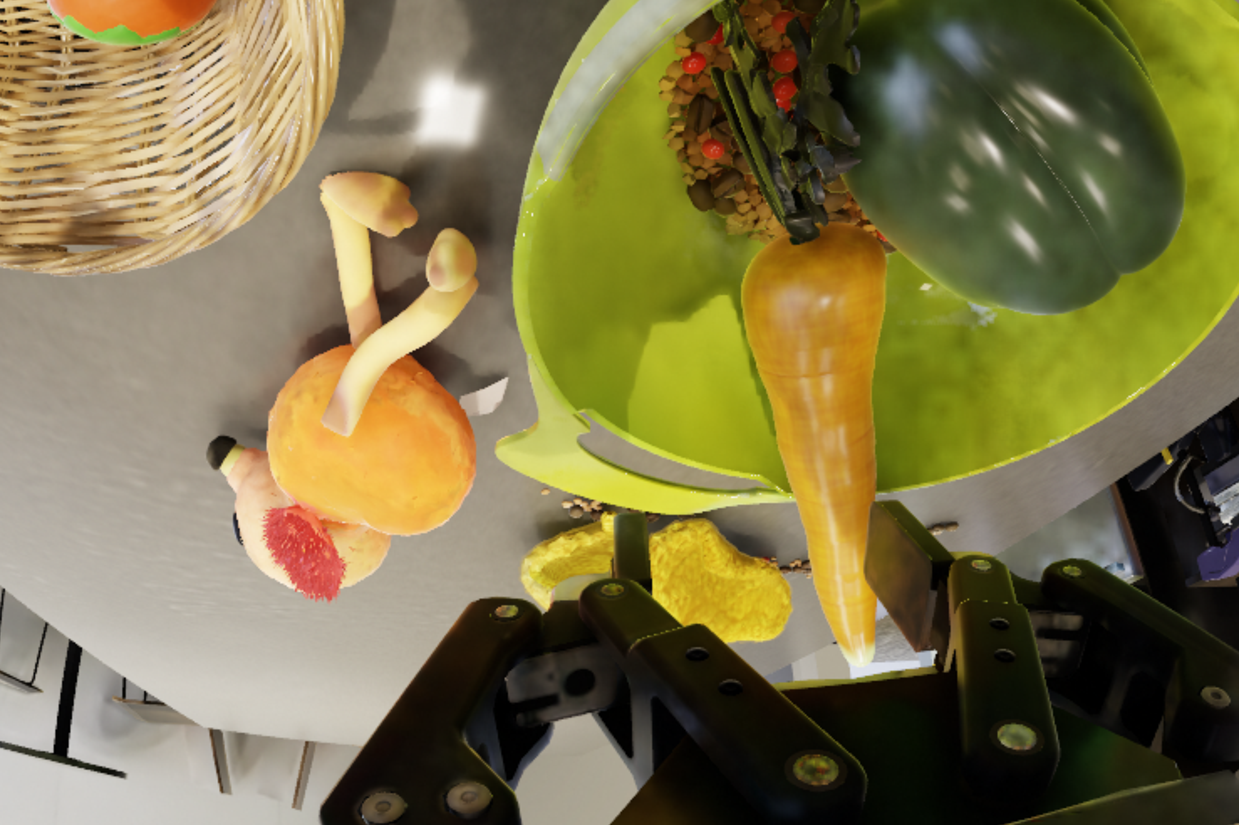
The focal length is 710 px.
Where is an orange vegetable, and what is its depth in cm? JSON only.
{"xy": [793, 309], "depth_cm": 16.3}
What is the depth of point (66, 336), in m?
0.249
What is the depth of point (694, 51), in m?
0.163
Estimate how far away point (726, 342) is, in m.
0.233
